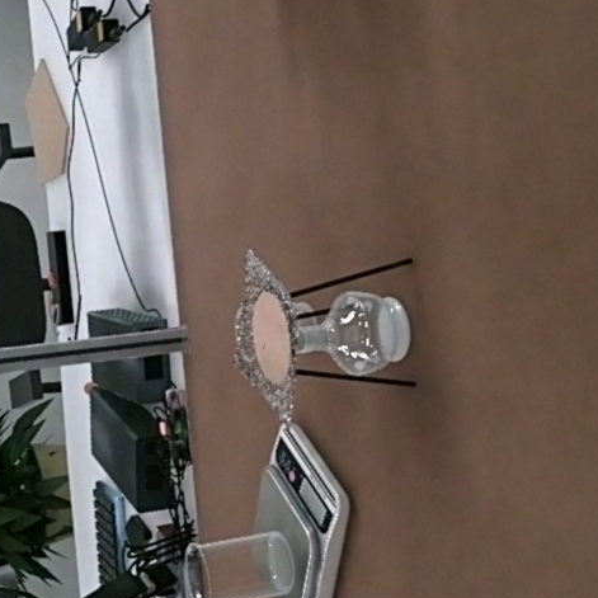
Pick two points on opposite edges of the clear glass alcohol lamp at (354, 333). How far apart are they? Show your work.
Real size ~ 7.1 cm
Edge pixels: (340, 366), (373, 294)
Size in pixels = sqrt((373 - 340)**2 + (366 - 294)**2) = 79 px
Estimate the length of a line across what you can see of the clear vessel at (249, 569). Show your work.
Real size ~ 11.9 cm
Edge pixels: (186, 580), (293, 563)
Size in pixels = sqrt((293 - 186)**2 + (580 - 563)**2) = 108 px
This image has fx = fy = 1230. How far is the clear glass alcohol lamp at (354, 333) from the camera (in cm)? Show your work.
Depth = focal length * real size / size in pixels = 1230 * 7.1 / 79 = 110.5 cm
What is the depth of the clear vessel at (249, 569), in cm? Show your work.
Depth = focal length * real size / size in pixels = 1230 * 11.9 / 108 = 135.5 cm
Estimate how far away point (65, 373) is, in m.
2.358
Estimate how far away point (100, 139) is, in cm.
199.9
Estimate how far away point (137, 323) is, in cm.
173.7
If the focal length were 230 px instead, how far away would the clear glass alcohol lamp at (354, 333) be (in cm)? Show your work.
Depth = focal length * real size / size in pixels = 230 * 7.1 / 79 = 20.7 cm
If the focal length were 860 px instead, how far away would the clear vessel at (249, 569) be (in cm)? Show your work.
Depth = focal length * real size / size in pixels = 860 * 11.9 / 108 = 94.8 cm
